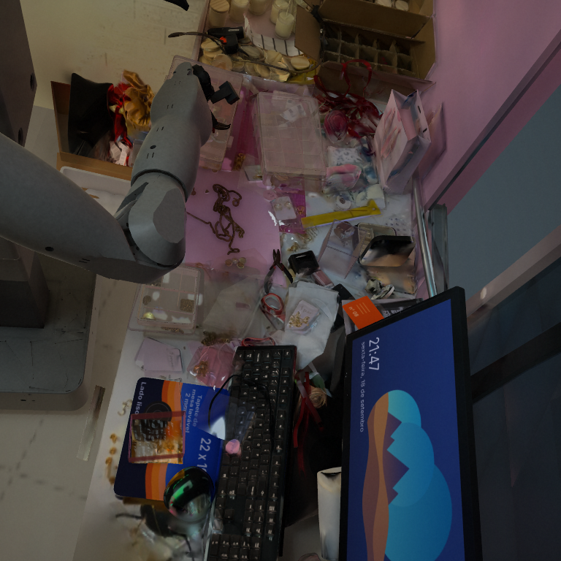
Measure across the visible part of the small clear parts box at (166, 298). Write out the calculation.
Actual size ~ 12.7 cm
Endpoints: (136, 296), (198, 302)
Apparent size = sqrt((198 - 136)**2 + (302 - 296)**2) = 62 px
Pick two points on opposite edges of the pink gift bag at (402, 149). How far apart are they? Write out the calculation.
Actual size ~ 23.8 cm
Endpoints: (402, 94), (402, 192)
Apparent size = 192 - 94 = 98 px
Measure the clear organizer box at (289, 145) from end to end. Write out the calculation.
Actual size ~ 25.3 cm
Endpoints: (281, 94), (296, 190)
Apparent size = sqrt((296 - 281)**2 + (190 - 94)**2) = 97 px
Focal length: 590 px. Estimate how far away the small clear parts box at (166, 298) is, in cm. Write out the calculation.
Distance from the camera = focal length * actual size / apparent size = 590 * 12.7 / 62 = 120.9 cm
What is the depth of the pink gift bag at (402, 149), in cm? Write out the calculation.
Distance from the camera = focal length * actual size / apparent size = 590 * 23.8 / 98 = 143.3 cm
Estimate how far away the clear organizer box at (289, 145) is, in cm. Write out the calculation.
Distance from the camera = focal length * actual size / apparent size = 590 * 25.3 / 97 = 153.9 cm
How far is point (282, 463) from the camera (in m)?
1.07
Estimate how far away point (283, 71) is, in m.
1.54
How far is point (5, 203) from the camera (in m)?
0.70
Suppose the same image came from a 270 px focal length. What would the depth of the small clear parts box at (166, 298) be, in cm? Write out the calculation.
Distance from the camera = focal length * actual size / apparent size = 270 * 12.7 / 62 = 55.3 cm
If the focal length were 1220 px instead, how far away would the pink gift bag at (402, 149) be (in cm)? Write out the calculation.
Distance from the camera = focal length * actual size / apparent size = 1220 * 23.8 / 98 = 296.3 cm
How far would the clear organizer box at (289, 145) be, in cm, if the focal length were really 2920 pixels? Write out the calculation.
Distance from the camera = focal length * actual size / apparent size = 2920 * 25.3 / 97 = 761.6 cm
